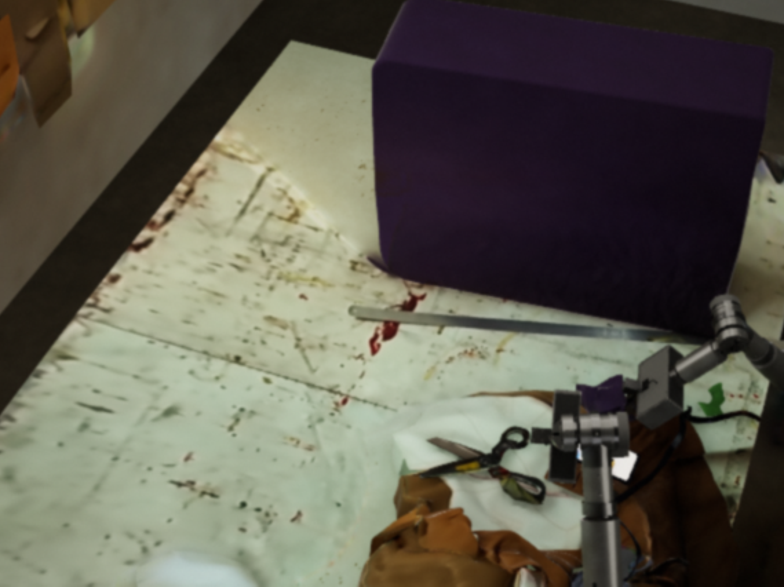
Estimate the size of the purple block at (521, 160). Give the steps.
Real span: about 81.2 cm
Opposite edges: (373, 138), (750, 194)
Span in the image = sqrt((750 - 373)^2 + (194 - 138)^2) = 381 px
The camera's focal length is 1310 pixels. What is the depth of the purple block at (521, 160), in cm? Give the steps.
Distance = focal length * real span / span in the image = 1310 * 81.2 / 381 = 279.2 cm
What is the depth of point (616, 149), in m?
2.703
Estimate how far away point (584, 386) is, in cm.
264.9
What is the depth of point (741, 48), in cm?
272.1
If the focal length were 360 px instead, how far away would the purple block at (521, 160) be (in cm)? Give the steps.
Distance = focal length * real span / span in the image = 360 * 81.2 / 381 = 76.7 cm
